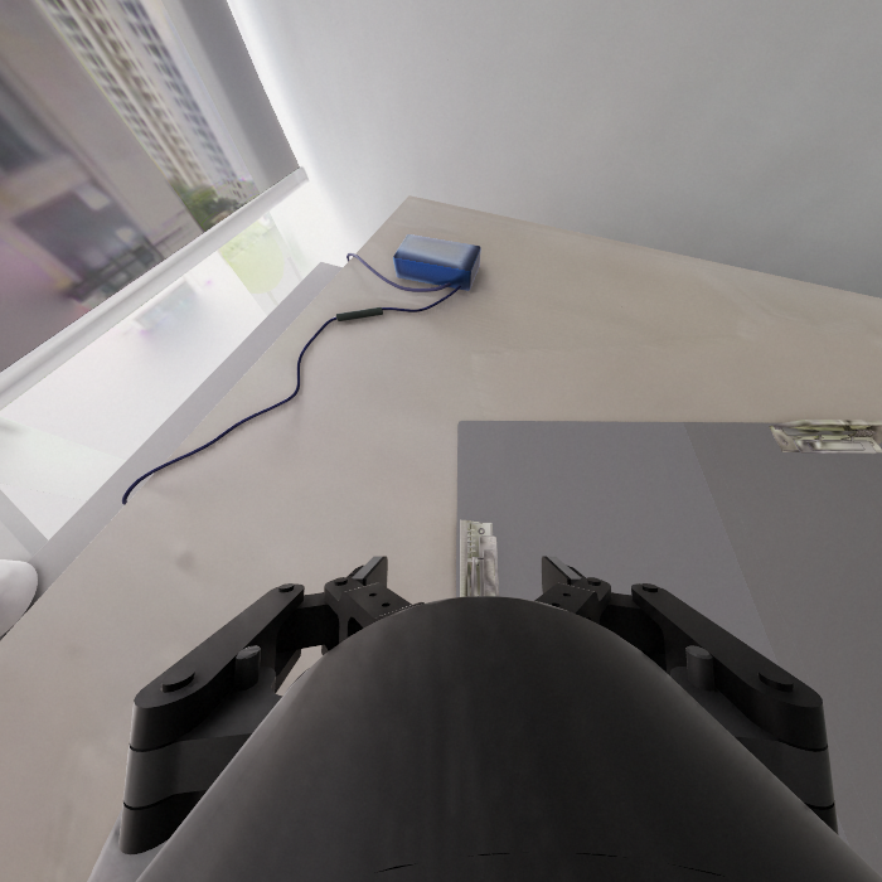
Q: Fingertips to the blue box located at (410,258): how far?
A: 0.384m
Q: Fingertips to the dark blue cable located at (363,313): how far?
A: 0.332m
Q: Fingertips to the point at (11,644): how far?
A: 0.351m
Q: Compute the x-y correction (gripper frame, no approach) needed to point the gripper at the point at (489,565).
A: 0.022m right, 0.018m down
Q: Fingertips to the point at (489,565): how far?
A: 0.075m
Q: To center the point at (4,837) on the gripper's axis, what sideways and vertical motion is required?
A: 0.277m left, 0.163m down
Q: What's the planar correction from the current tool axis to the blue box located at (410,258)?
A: 0.066m left, 0.336m up
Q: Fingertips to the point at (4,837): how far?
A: 0.322m
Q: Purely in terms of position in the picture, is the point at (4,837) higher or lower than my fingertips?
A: lower
